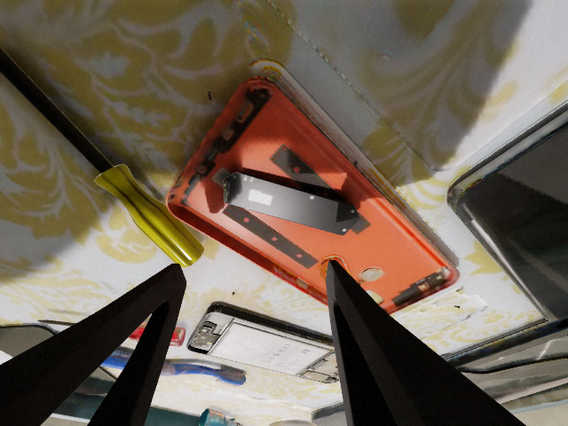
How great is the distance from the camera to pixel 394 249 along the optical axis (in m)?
0.127

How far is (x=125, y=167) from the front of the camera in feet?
0.309

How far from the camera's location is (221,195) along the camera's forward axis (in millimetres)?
107

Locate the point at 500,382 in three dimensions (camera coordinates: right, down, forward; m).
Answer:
(0.223, 0.175, 0.214)

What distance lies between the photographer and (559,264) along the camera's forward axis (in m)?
0.123

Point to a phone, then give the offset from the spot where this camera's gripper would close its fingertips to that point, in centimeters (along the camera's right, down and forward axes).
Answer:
[317,351], offset (4.3, 9.8, 9.4)

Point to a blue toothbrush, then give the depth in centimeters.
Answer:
(191, 369), 21.1 centimeters

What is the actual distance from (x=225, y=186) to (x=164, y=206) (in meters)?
0.034

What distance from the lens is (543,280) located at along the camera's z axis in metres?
0.131

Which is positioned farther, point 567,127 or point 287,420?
point 287,420

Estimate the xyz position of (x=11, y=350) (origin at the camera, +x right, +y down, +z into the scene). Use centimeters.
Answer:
(-26.5, 13.3, 20.1)

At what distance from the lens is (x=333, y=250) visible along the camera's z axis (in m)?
0.127

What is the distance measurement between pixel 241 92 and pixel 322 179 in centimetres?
5.1

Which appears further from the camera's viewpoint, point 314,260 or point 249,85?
point 314,260

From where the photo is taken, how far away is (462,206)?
0.332 ft

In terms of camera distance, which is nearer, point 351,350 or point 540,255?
point 351,350

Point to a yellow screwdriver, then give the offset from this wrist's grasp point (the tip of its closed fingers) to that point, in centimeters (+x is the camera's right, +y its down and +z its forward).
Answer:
[154,225], offset (-4.9, -2.0, 0.8)

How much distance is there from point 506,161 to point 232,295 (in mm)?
170

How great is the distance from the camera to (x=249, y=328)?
0.546 feet

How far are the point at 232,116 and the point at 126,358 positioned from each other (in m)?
0.251
